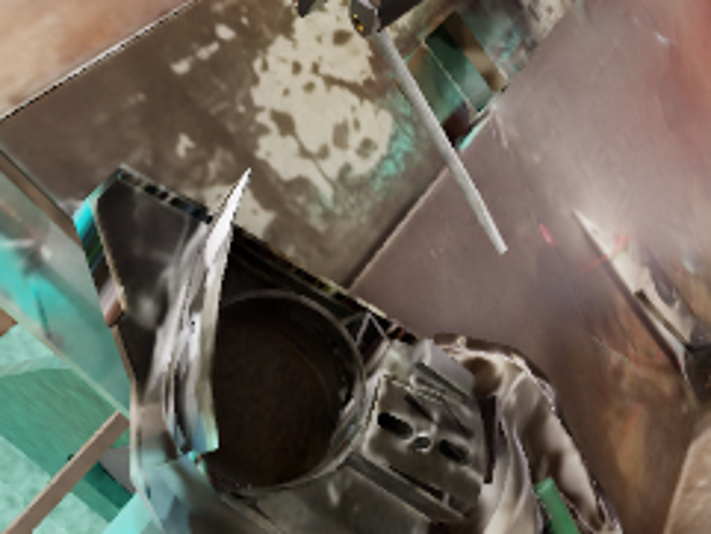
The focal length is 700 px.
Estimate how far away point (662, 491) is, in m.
0.479
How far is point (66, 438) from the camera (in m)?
0.878
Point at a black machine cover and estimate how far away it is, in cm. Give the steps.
Position in the image: (261, 467)
Edges: (156, 528), (365, 303)
Apparent size = √((365 - 156)² + (528 - 303)²) = 307 px
True size ≈ 13.4 cm
Distance = focal length × true size / apparent size = 700 × 13.4 / 307 = 30.6 cm
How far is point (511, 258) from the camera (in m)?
0.436
